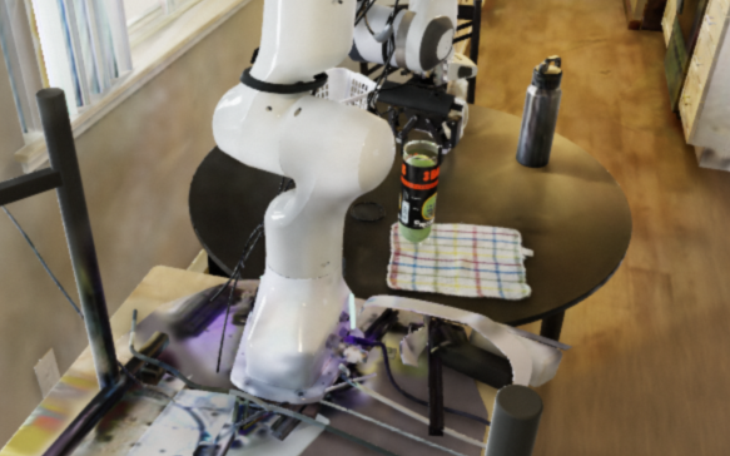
Prompt: What's the depth to the spot at pixel <458, 360>?
Response: 1.13 metres.

Prompt: Tell me the distance from the viewpoint to the spot at pixel <95, 239>.
Response: 2.02 metres.

Prompt: Estimate, in the real 3D scene, the distance from the black round lid at pixel <371, 213> to the spot at pixel <95, 239>.
Response: 0.80 metres.

Prompt: Checking: how far is the black round lid at pixel <371, 213> from my camera right now?
Response: 1.74 metres.

Prompt: what is distance of the checkered cloth at pixel <420, 268> to the camera
Response: 1.57 metres.

Prompt: Camera-to-black chair at pixel <471, 9> range?
Response: 2.68 metres.

Prompt: What's the distance to the canister at pixel <415, 218> from the camera position?
Response: 1.53 metres.

Prompt: Depth to the spot at pixel <385, 13>, please.
Response: 1.25 metres.

